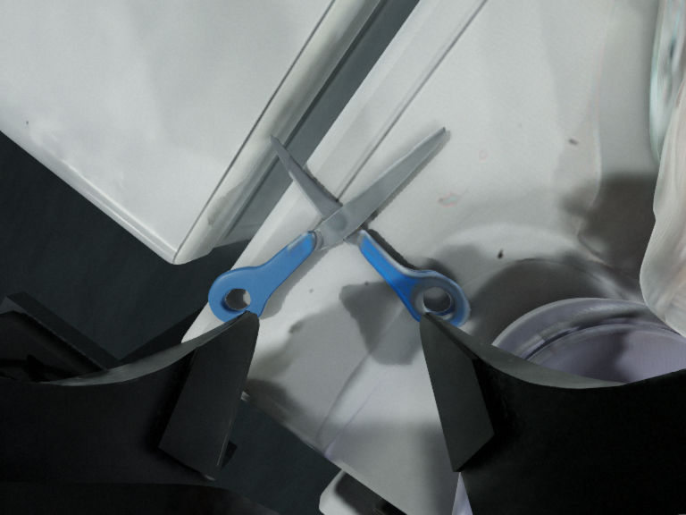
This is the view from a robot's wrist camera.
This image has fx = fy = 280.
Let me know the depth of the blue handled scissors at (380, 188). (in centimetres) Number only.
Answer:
18.5
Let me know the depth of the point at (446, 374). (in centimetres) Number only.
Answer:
11.0
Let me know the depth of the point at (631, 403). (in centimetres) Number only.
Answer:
4.0
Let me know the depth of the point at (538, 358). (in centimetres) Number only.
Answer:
16.7
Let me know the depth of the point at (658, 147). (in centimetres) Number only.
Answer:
17.3
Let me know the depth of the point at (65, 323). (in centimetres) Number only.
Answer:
22.6
